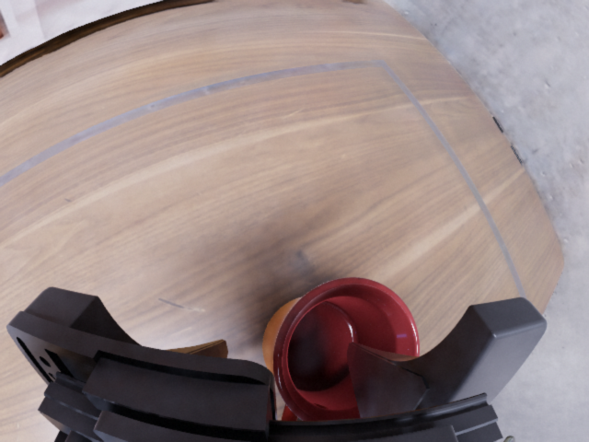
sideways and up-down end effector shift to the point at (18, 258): 252 millimetres to the left, then 30 millimetres up
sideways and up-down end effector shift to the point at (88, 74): 253 millimetres to the left, then 196 millimetres up
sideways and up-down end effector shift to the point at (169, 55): 152 millimetres to the left, then 203 millimetres up
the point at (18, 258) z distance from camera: 162 millimetres
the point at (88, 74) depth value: 241 millimetres
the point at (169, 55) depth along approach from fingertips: 232 millimetres
